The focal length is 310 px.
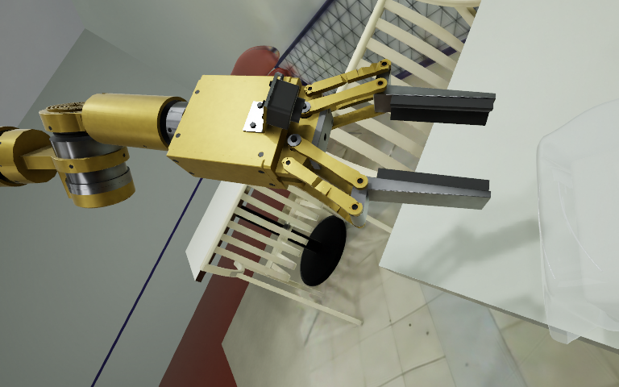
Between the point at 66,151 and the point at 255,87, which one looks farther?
the point at 66,151

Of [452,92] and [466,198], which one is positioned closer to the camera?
[466,198]

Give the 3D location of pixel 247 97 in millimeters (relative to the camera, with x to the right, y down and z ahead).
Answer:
(-50, -78, 247)

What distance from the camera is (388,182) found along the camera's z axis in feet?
0.657

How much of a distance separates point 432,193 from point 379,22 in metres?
0.691

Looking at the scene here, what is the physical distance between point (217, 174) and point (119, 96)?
0.412ft

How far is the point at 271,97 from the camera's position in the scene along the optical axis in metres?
0.199

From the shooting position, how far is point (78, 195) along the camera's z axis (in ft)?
1.074

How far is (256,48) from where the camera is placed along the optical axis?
75.26 inches

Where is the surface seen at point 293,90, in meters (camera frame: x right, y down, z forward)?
(-0.010, -0.068, 0.204)

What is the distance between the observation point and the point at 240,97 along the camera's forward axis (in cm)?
24.9

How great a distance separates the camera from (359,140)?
693mm

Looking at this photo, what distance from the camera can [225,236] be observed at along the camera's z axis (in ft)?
3.856

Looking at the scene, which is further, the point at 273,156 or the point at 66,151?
the point at 66,151

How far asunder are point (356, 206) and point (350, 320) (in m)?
1.366

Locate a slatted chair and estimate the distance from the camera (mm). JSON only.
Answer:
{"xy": [411, 68], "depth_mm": 736}

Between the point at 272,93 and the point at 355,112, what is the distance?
0.083m

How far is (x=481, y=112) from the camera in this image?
21.6 centimetres
